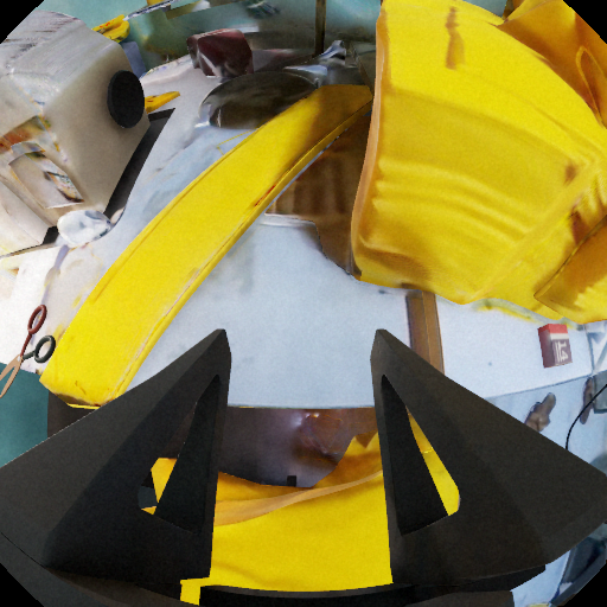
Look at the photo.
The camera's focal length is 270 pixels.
The range from the camera to the narrow yellow strip at (x=140, y=283) is 6.3 in.
Of the surface at (x=200, y=377) and the surface at (x=61, y=370), the one with the larger depth is the surface at (x=61, y=370).
The range from the camera to the surface at (x=254, y=415) is 31.4 in.
From where the picture was taken, the surface at (x=213, y=39) is about 8.6 in away.
The depth gap between the surface at (x=398, y=407) and the farther surface at (x=141, y=254) is 3.7 in.
The camera's distance to the surface at (x=184, y=438) comes out to 30.2 in.
The surface at (x=254, y=415) lies at a distance from the narrow yellow strip at (x=140, y=283) of about 29.0 in.
